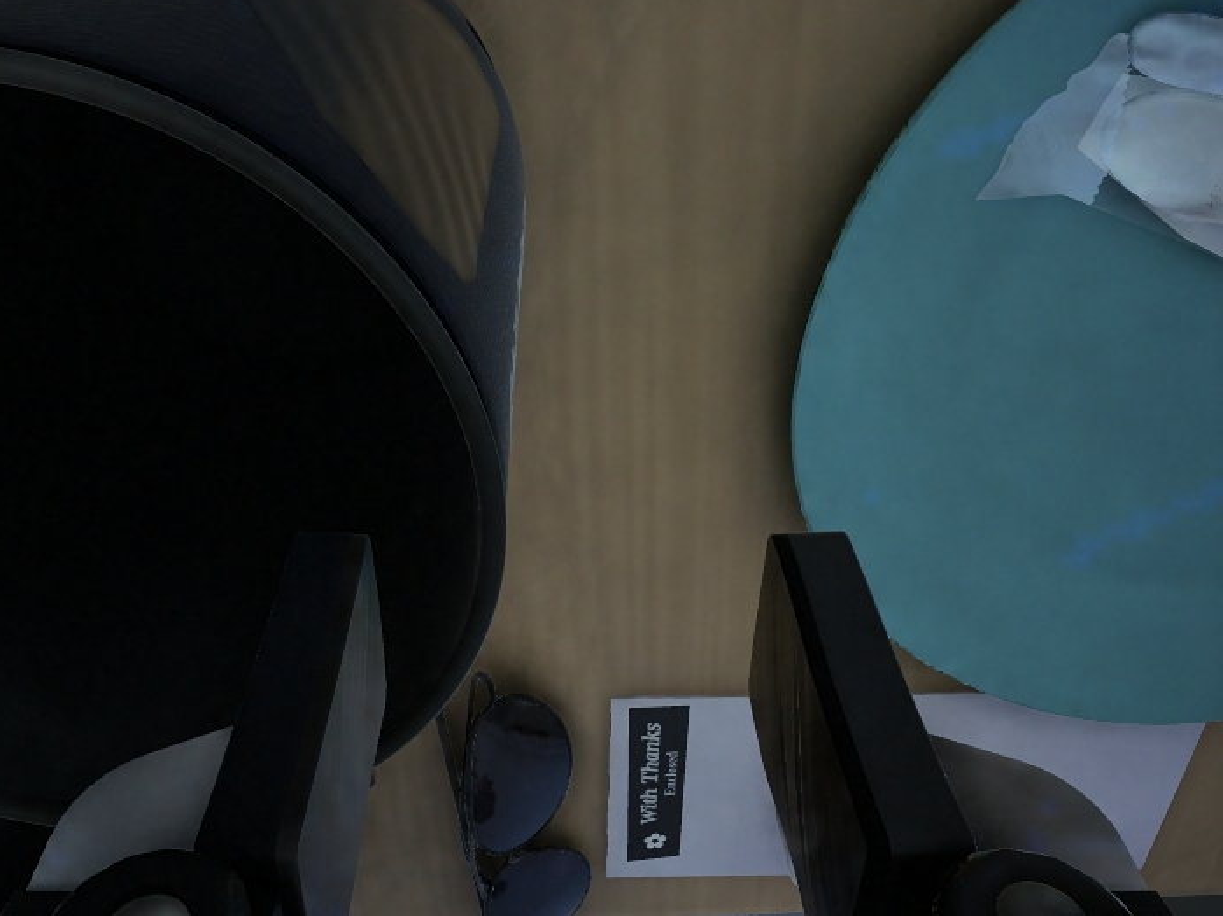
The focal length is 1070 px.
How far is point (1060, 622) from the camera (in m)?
0.35
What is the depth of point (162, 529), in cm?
20.0
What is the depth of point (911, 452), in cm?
31.6
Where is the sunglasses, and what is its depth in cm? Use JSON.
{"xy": [507, 776], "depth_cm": 36.8}
